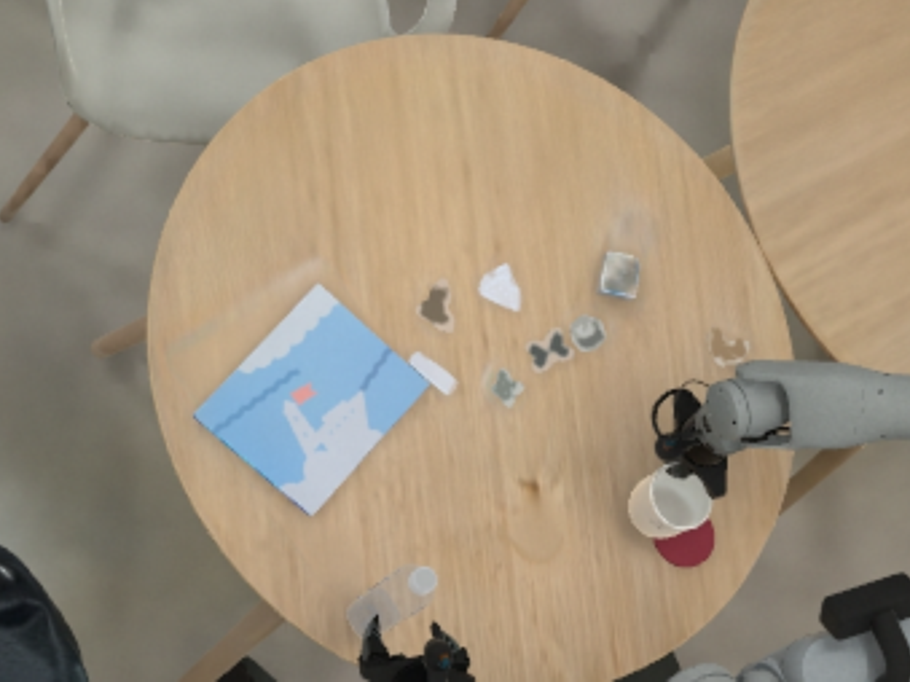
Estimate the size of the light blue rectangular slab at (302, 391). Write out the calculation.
Actual size ~ 20.6 cm
Edge pixels: (255, 349), (370, 452)
Size in the image = sqrt((370 - 255)**2 + (452 - 349)**2) = 154 px
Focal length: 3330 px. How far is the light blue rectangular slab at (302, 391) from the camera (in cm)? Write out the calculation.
Depth = focal length * actual size / size in the image = 3330 * 20.6 / 154 = 445.4 cm
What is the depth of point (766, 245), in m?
4.758
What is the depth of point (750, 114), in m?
4.818
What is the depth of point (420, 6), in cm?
559.9
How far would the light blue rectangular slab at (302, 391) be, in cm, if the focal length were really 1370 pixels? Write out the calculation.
Depth = focal length * actual size / size in the image = 1370 * 20.6 / 154 = 183.3 cm
